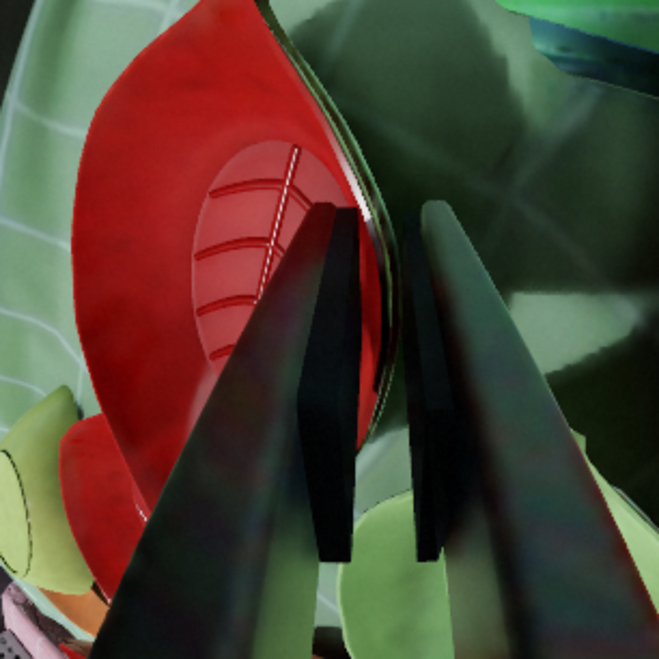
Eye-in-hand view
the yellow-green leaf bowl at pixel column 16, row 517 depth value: 18.0 cm.
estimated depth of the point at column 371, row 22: 8.7 cm.
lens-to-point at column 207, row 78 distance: 7.8 cm.
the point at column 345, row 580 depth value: 10.3 cm.
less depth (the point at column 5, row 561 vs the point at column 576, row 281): The point at column 576, row 281.
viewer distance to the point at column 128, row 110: 8.4 cm.
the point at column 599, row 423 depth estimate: 8.8 cm.
